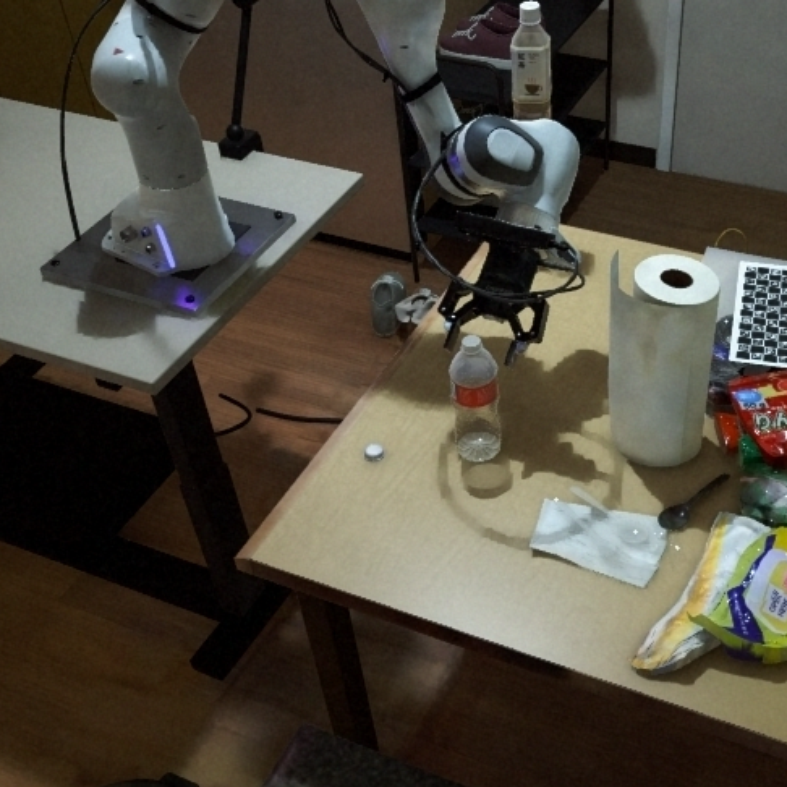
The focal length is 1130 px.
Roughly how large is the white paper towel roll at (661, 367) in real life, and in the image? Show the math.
Real span ≈ 29.9 cm
Opposite edges: (658, 466), (666, 254)
Span in the image = √((666 − 658)² + (466 − 254)²) = 212 px
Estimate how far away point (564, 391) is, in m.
1.72
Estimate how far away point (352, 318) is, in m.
3.12
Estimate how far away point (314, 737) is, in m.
1.63
